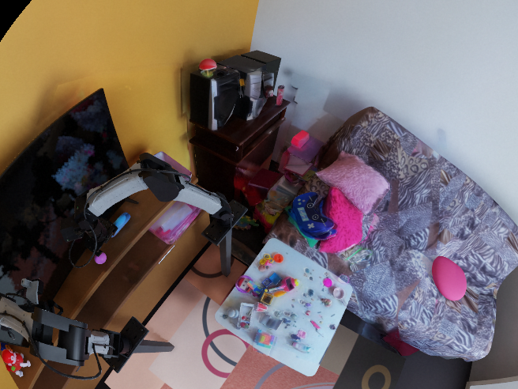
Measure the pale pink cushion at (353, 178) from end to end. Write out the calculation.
True span ≈ 35.6 cm
Edge pixels: (333, 162), (381, 201)
Span in the image = sqrt((381 - 333)^2 + (201 - 162)^2) = 62 px
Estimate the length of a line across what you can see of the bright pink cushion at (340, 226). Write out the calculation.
True span ≈ 31.1 cm
Edge pixels: (338, 252), (344, 194)
Span in the image = sqrt((344 - 338)^2 + (252 - 194)^2) = 58 px
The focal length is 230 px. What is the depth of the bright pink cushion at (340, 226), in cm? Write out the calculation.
Depth = focal length * true span / span in the image = 230 * 31.1 / 58 = 123.3 cm
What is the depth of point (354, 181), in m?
1.163
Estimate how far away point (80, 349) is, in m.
0.270
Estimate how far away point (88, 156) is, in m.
0.554
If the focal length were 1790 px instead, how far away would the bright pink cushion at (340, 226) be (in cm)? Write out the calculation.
Depth = focal length * true span / span in the image = 1790 * 31.1 / 58 = 959.8 cm
